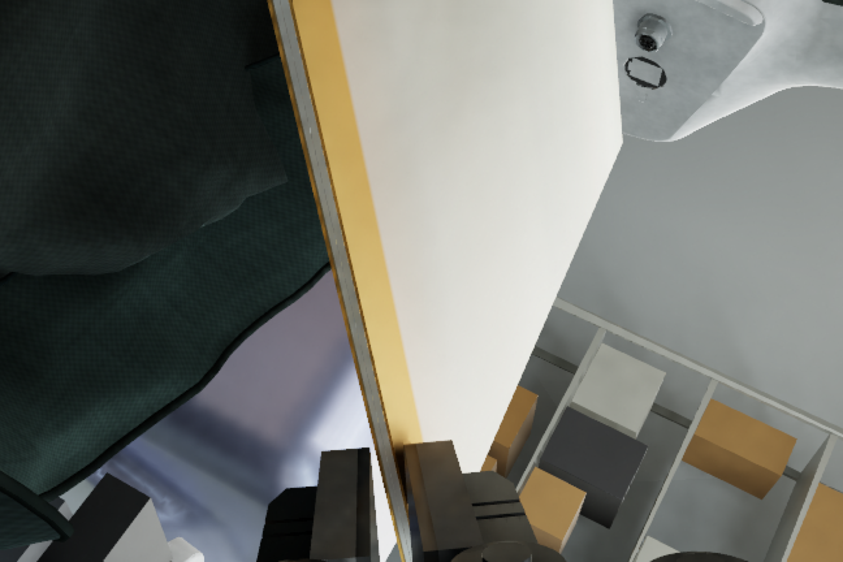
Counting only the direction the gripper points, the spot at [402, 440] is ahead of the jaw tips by 0.007 m.
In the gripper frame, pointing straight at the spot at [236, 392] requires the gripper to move down.
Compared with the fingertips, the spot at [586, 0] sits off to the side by 0.045 m to the right.
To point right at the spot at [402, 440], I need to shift 0.001 m to the right and 0.011 m up.
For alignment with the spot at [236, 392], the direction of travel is left.
